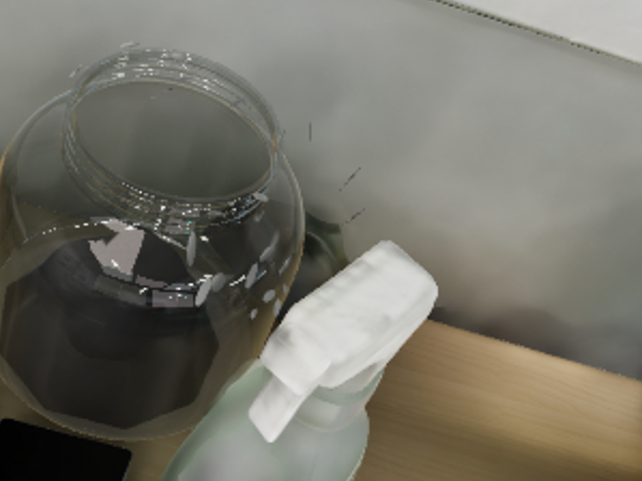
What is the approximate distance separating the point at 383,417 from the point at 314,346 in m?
0.322

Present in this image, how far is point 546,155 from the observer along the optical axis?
0.695 metres

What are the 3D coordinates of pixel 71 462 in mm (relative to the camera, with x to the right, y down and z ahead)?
(-137, 122, 588)

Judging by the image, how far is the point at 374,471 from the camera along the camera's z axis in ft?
2.239

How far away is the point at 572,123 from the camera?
2.213 feet

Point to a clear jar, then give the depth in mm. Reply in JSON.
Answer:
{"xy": [166, 293], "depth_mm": 541}

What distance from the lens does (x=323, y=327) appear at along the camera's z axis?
1.337ft

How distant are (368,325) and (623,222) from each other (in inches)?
14.45

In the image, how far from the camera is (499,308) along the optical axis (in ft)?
2.639

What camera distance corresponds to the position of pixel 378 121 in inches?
27.07

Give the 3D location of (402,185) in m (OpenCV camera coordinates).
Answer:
(0.053, -0.036, 0.725)

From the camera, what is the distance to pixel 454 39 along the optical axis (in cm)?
63.8

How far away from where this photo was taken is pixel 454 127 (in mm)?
686

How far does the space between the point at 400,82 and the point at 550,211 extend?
0.144 metres
